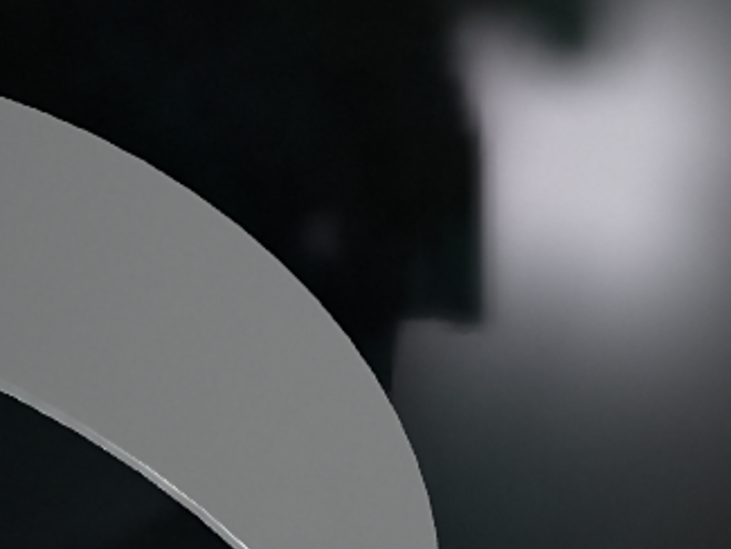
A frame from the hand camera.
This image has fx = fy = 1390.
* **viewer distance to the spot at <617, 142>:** 141 millimeters.
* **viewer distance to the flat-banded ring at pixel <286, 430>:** 100 millimeters.
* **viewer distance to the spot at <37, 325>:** 89 millimeters.
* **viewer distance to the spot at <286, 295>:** 112 millimeters.
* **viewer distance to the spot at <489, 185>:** 144 millimeters.
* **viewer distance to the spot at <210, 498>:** 88 millimeters.
